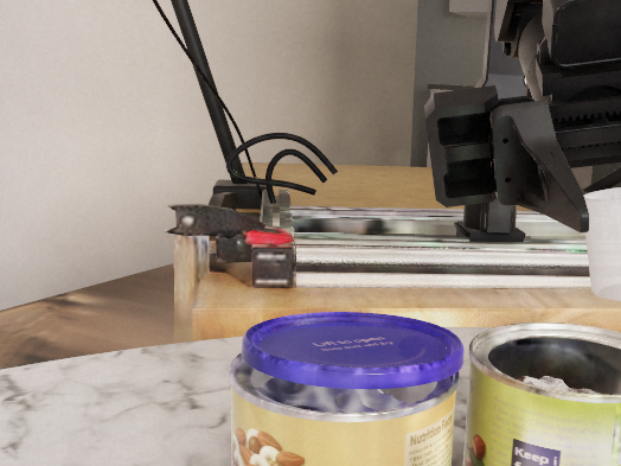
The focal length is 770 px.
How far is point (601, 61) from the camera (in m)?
0.412
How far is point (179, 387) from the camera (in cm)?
42.1
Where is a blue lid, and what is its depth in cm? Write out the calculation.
Position in the image: (394, 357)
Edges: (241, 350), (464, 350)
Size in pixels = 464 - 241 = 223 px
Real size ~ 8.3 cm
Distance from the camera = focal length * real size / size in pixels = 770 * 8.3 / 223 = 28.7 cm
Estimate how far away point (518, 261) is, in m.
0.759
